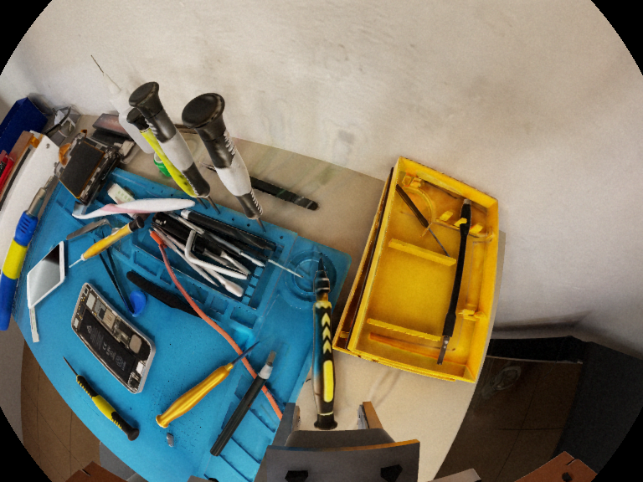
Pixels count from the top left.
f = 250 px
From where this photo was taken, how far away is the gold handled screwdriver located at [181, 402]?
Close to 14.6 cm.

In the actual world, the yellow black screwdriver located at [326, 375] is how far from the open silver phone located at [102, 318]?
Around 22.1 cm.

What's the camera depth reading for the yellow tool case located at [412, 279]?
The yellow tool case located at [412, 279] sits about 16.9 cm away.

Depth ordering question: the yellow black screwdriver located at [326, 375] in front of the needle pick located at [244, 247] relative to the camera? (Y/N)
Y

